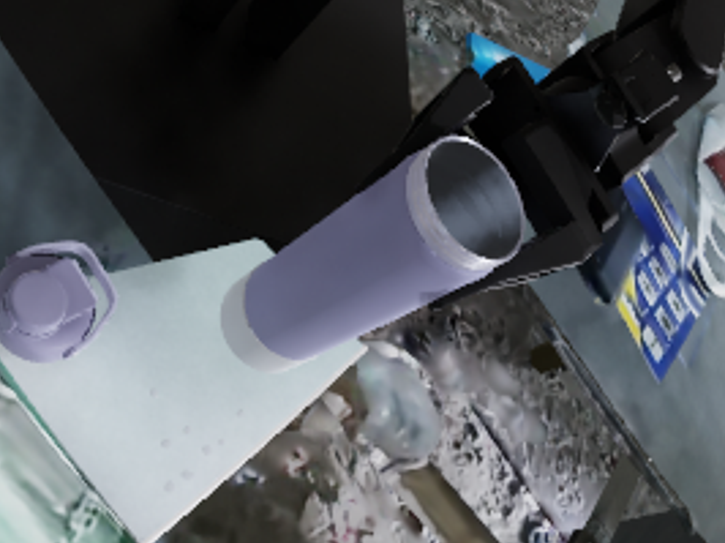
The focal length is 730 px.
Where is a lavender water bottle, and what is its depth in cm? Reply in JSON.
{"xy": [328, 285], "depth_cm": 37.1}
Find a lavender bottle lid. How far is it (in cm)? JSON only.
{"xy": [36, 320], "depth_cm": 41.4}
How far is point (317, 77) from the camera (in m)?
0.98
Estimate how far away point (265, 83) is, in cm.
92.7
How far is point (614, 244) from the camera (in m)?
0.55
